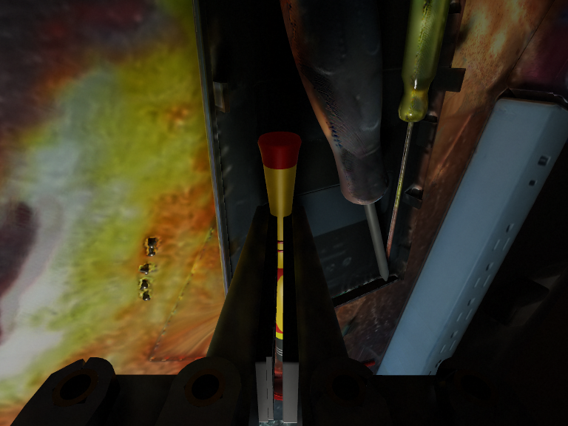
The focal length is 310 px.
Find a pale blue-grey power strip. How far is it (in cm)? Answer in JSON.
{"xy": [535, 127], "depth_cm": 18.1}
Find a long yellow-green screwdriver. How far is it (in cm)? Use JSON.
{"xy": [416, 81], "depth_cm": 14.0}
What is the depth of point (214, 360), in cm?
5.1
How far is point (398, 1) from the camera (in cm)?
13.2
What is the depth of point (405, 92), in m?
0.15
